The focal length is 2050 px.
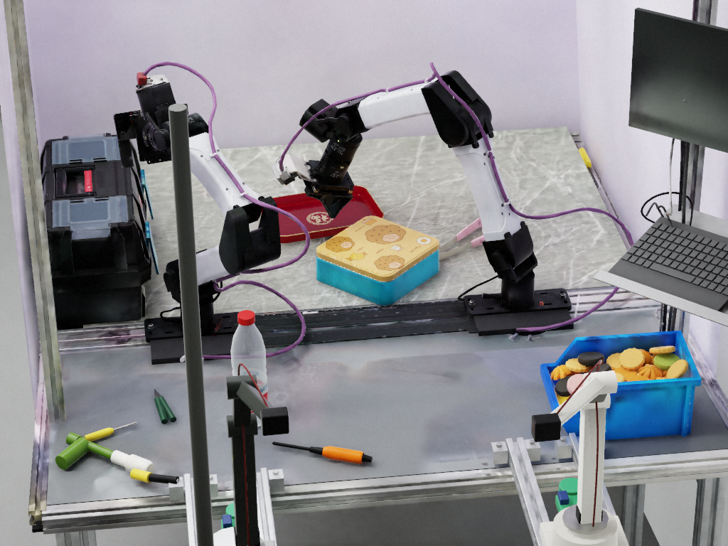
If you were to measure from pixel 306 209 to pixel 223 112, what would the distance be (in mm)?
355

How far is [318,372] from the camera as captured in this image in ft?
12.258

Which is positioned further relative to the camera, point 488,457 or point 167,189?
point 167,189

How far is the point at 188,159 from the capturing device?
2550mm

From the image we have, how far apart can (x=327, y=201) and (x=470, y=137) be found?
42.4 cm

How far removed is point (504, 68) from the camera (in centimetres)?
450.5

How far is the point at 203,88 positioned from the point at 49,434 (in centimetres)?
111.6

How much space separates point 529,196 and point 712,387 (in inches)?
30.16

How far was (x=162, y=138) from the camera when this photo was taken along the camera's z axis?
3622 millimetres

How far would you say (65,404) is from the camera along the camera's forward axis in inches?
144.08

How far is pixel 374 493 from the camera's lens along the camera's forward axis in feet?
11.280

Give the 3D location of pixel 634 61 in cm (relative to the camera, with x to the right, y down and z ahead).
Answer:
(44.9, -35.1, 339.5)

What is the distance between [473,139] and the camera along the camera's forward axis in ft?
12.354

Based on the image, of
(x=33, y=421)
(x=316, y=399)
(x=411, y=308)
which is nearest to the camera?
(x=316, y=399)

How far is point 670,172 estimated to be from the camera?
137.94 inches

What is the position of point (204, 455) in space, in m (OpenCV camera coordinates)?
(-0.216, 0.247, 2.775)

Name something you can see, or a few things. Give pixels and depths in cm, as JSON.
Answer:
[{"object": "computer keyboard", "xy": [704, 275], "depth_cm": 337.3}, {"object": "square tin lid", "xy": [377, 247], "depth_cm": 399.7}, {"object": "orange screwdriver", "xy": [334, 456], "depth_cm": 350.3}]

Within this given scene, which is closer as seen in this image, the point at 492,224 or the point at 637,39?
the point at 637,39
